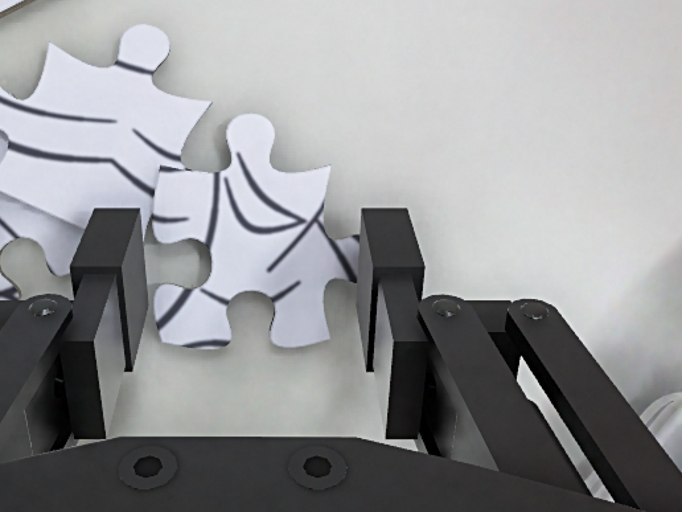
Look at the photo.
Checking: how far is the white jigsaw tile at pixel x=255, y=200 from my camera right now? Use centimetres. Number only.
13.1
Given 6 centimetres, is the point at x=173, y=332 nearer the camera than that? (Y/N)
N
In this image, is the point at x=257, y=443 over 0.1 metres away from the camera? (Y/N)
N
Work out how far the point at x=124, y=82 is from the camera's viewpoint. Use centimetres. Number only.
12.9
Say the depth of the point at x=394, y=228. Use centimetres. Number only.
11.8
